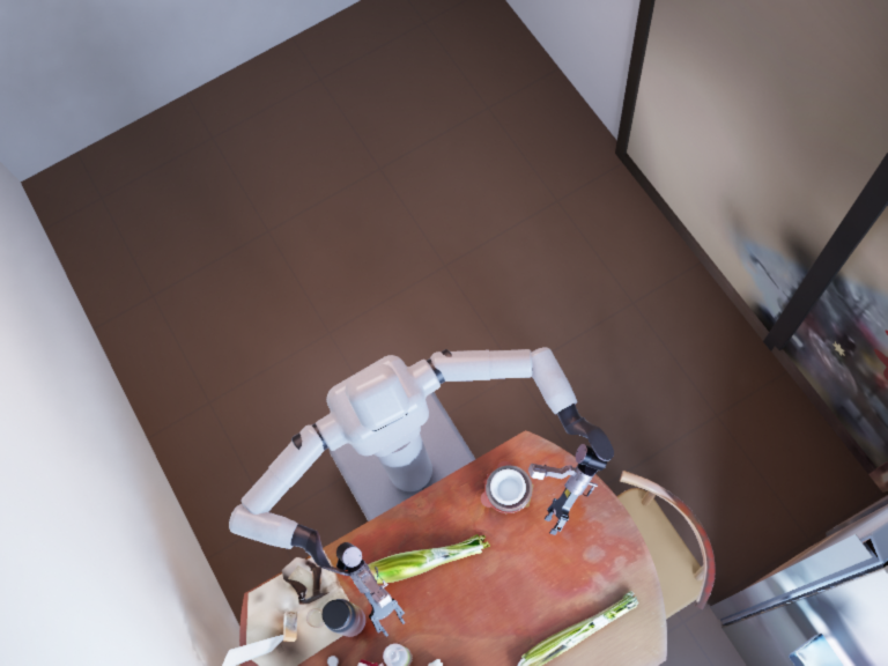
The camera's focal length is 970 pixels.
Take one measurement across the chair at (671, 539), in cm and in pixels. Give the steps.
True span ≈ 43.8 cm
Edges: (646, 478), (699, 607)
Span in the image = √((699 - 646)² + (607 - 478)²) = 139 px
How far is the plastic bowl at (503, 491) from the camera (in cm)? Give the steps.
True span ≈ 11.1 cm
Edges: (507, 469), (507, 503)
Span in the image = 503 - 469 = 34 px
Distance from the camera = focal length · true span / span in the image = 970 · 11.1 / 34 = 316.7 cm
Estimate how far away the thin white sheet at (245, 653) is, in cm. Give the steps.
True span ≈ 17.4 cm
Edges: (224, 659), (278, 644)
Span in the image = √((278 - 224)² + (659 - 644)²) = 56 px
Distance from the camera = focal length · true span / span in the image = 970 · 17.4 / 56 = 301.4 cm
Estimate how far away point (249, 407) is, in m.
4.199
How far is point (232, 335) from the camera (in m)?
4.324
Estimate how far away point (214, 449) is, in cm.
414.5
